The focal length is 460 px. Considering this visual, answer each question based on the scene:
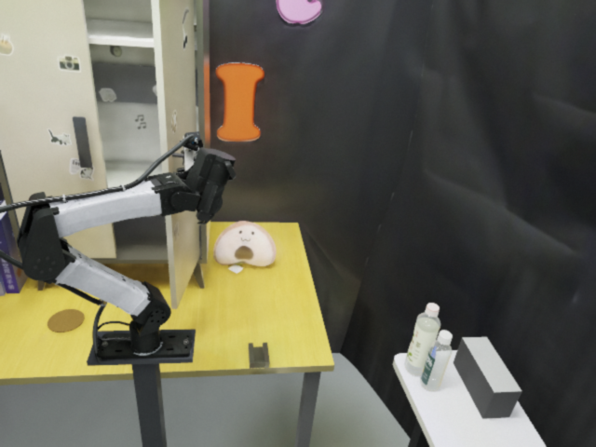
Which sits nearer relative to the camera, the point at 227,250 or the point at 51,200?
the point at 51,200

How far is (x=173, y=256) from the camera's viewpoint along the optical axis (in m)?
1.176

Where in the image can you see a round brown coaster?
(63, 320)

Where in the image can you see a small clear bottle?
[438,350]

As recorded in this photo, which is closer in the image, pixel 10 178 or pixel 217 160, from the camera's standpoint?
pixel 217 160

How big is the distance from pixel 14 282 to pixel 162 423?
2.194 ft

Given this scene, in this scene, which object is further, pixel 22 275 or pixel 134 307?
pixel 22 275

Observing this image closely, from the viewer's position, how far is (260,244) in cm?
163.8

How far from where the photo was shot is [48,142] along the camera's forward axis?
1.226 meters

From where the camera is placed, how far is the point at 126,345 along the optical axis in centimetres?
103.4

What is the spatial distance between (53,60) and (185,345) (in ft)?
2.487

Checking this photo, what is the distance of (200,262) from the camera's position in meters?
1.474

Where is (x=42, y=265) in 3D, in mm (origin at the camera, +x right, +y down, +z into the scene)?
(-431, 71, 781)

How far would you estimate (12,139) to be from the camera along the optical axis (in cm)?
121.1

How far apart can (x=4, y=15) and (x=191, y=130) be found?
1.591 feet

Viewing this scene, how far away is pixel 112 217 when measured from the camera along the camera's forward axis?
831 millimetres

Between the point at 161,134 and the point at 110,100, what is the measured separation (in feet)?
1.928

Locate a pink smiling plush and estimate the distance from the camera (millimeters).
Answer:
(233, 249), 1633 millimeters

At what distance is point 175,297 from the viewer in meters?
1.243

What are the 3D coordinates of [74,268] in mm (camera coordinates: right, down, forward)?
(-400, 81, 830)

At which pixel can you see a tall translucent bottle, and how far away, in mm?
(415, 359), 1238 mm
